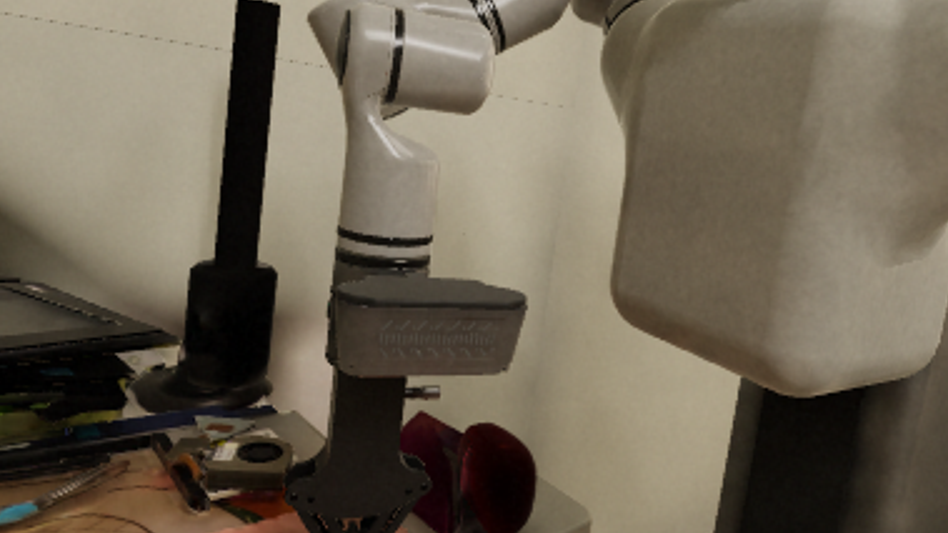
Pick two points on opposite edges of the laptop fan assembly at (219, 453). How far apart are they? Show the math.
Real span ≈ 10.7 cm
Edge pixels: (170, 449), (292, 460)
Apparent span = √((292 − 170)² + (460 − 449)²) = 122 px
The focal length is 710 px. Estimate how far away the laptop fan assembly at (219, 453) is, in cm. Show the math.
Distance from the camera = focal length × real span / apparent span = 710 × 10.7 / 122 = 62.3 cm
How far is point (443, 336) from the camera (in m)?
0.357
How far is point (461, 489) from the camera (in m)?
0.993
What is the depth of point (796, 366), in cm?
43.8
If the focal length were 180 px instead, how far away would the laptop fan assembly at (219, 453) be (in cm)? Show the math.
Distance from the camera = focal length × real span / apparent span = 180 × 10.7 / 122 = 15.8 cm
